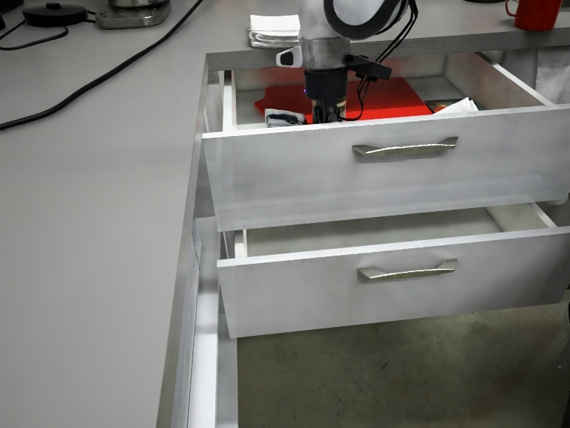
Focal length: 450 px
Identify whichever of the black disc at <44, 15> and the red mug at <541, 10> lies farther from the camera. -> The black disc.
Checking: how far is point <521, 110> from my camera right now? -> Around 73.7 centimetres.
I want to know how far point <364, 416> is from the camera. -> Around 124.2 centimetres.
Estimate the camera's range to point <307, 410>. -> Around 126.2 centimetres.
